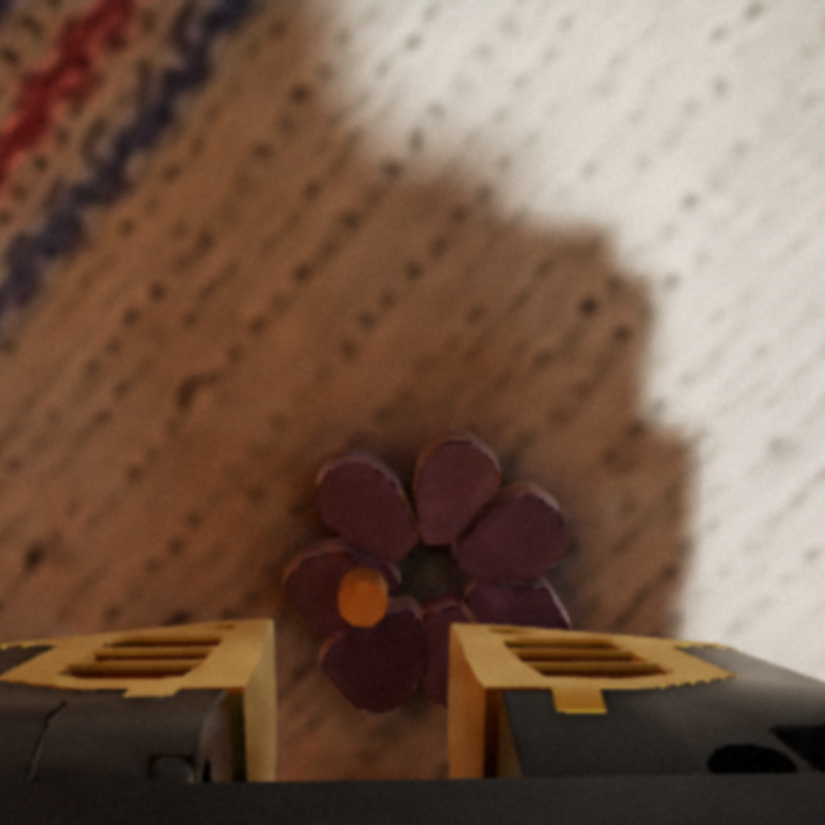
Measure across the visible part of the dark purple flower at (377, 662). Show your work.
Real span ≈ 1.4 cm
Edges: (336, 688), (425, 633)
Span in pixels = √((425 - 336)² + (688 - 633)²) = 105 px
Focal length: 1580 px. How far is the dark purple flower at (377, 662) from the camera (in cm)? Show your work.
Distance from the camera = focal length · real span / span in pixels = 1580 · 1.4 / 105 = 21.1 cm
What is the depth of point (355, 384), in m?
0.194
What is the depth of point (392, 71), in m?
0.183
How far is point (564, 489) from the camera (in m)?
0.198
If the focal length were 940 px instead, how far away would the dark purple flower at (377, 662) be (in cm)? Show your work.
Distance from the camera = focal length · real span / span in pixels = 940 · 1.4 / 105 = 12.5 cm
